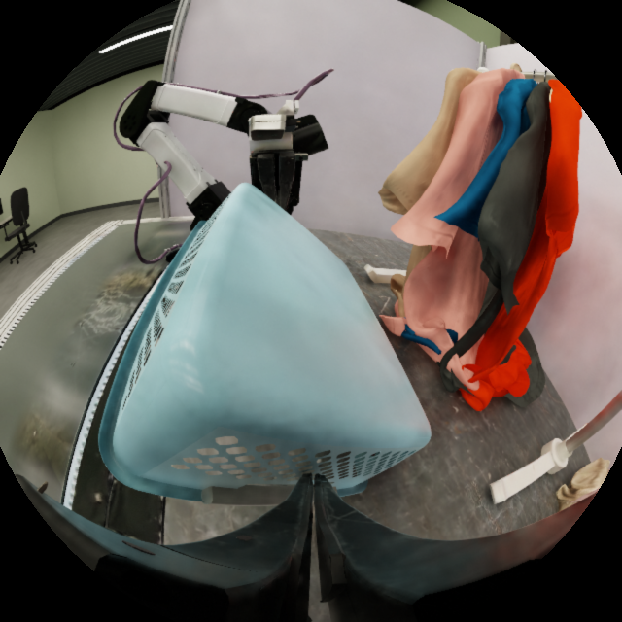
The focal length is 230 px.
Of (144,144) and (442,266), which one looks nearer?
(442,266)

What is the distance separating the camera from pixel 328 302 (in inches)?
6.08

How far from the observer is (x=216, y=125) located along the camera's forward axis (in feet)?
1.703

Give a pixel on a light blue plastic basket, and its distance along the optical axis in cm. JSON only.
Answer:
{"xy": [285, 315], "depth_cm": 9.8}

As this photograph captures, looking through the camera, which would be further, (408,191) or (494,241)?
(408,191)

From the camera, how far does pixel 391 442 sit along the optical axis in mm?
102

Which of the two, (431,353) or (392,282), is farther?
(392,282)

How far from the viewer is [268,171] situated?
0.271m

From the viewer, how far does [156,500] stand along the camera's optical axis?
0.439 feet

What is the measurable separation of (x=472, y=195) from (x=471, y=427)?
29.2 cm

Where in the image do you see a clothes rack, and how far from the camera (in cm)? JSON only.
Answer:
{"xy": [507, 482], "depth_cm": 15.5}

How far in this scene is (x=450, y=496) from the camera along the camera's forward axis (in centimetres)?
17.2

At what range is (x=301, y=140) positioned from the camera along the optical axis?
31.0 centimetres

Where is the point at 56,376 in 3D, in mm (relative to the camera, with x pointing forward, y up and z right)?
(182, -95, -367)

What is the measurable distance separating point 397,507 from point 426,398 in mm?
155

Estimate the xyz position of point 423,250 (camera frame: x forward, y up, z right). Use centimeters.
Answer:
(30.3, 8.8, 16.2)

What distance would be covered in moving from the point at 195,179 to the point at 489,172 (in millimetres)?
443

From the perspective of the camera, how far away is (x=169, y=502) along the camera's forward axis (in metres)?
0.139

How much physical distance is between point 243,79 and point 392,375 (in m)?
0.827
